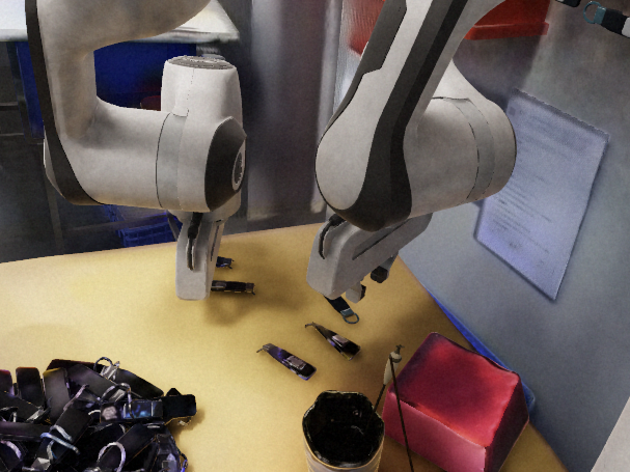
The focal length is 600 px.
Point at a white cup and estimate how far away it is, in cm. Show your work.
Position in the image: (322, 440)
Edges: (302, 431), (384, 431)
Span in the image = 384 - 302 = 82 px
Actual span ≈ 7.1 cm
Depth = focal length * actual span / span in the image = 600 * 7.1 / 82 = 52.0 cm
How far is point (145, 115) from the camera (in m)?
0.569
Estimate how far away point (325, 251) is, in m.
0.581
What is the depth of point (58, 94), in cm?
48.7
